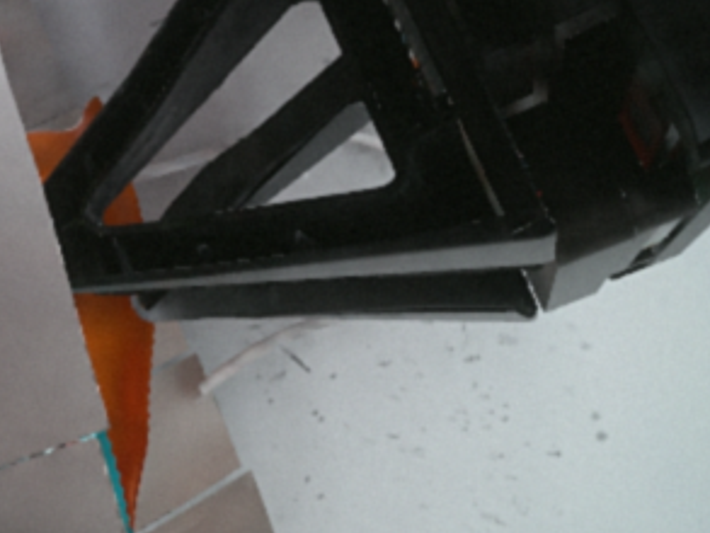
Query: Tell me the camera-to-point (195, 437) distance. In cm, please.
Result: 22.6
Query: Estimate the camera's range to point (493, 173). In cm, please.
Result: 10.4
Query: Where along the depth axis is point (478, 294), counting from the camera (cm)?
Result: 16.6
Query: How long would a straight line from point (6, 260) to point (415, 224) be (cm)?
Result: 7.2
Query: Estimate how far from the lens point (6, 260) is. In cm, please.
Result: 6.2
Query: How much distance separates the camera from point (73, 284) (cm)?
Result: 13.1
